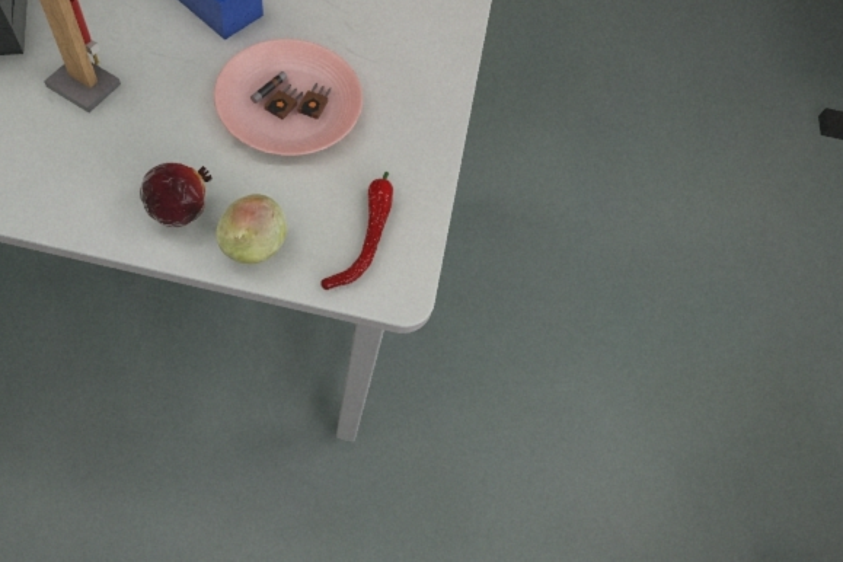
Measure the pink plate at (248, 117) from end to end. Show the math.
Actual size ≈ 19.3 cm
Opposite edges: (214, 97), (362, 97)
Apparent size = 362 − 214 = 148 px
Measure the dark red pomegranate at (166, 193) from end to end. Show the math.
Actual size ≈ 7.3 cm
Opposite edges: (140, 190), (204, 199)
Apparent size = √((204 − 140)² + (199 − 190)²) = 65 px
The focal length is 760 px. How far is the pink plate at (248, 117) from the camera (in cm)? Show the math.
Depth = focal length × actual size / apparent size = 760 × 19.3 / 148 = 99.1 cm
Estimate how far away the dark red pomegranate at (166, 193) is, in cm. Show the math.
Depth = focal length × actual size / apparent size = 760 × 7.3 / 65 = 85.4 cm
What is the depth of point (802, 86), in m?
2.165
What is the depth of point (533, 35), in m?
2.145
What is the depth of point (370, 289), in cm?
90.4
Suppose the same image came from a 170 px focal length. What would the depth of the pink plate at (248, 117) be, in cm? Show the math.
Depth = focal length × actual size / apparent size = 170 × 19.3 / 148 = 22.2 cm
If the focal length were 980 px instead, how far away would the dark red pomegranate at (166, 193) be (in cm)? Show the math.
Depth = focal length × actual size / apparent size = 980 × 7.3 / 65 = 110.1 cm
